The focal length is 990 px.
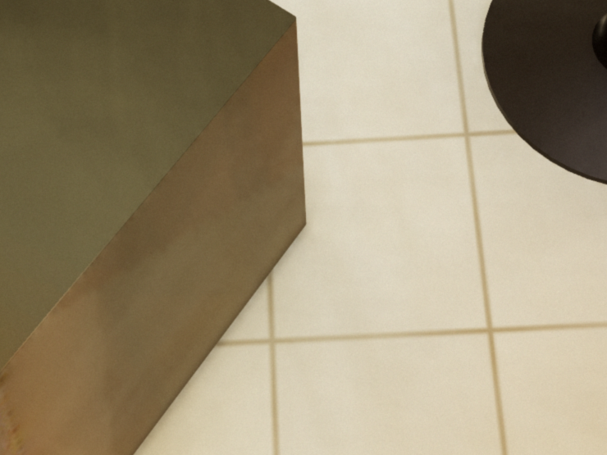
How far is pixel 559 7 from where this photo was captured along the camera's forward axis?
3.363 ft

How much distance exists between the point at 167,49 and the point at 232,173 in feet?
0.35

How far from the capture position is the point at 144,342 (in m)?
0.74

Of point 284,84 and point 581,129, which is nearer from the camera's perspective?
point 284,84

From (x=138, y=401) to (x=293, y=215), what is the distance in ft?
0.72

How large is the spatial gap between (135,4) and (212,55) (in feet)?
0.21

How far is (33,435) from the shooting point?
2.121 ft

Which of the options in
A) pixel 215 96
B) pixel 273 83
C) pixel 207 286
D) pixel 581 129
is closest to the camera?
pixel 215 96

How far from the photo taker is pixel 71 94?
0.61 metres

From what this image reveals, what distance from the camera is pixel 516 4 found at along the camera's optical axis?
103.3 centimetres

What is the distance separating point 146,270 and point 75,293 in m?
0.09

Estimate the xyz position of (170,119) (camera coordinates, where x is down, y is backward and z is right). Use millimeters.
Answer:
(-66, -604, -81)

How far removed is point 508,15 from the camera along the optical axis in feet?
3.38

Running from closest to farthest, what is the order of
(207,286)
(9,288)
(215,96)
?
1. (9,288)
2. (215,96)
3. (207,286)

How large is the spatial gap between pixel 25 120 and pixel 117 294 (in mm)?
124

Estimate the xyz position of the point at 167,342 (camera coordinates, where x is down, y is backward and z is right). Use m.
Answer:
(0.091, -0.787, -0.108)

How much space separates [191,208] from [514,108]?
448 millimetres

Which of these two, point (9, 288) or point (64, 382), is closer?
point (9, 288)

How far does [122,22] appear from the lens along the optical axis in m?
0.63

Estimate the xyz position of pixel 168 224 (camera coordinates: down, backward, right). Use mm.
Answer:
(-2, -640, -87)

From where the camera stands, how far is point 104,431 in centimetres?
77.4

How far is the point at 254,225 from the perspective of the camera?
810mm

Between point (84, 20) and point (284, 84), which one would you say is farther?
point (284, 84)
